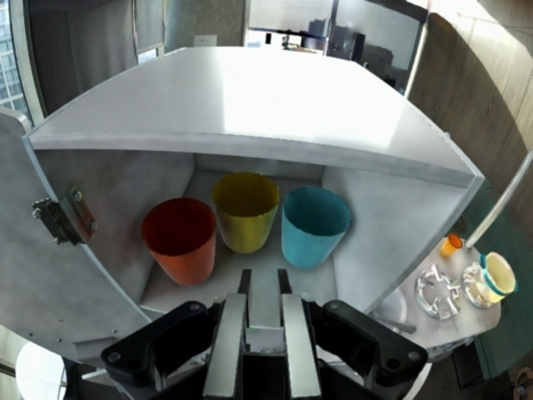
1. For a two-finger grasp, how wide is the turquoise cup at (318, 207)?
7.5 cm.
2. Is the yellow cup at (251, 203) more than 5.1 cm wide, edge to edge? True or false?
True.
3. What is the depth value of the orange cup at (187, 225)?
27.7 cm.
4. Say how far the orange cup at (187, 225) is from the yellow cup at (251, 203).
9.3 cm.
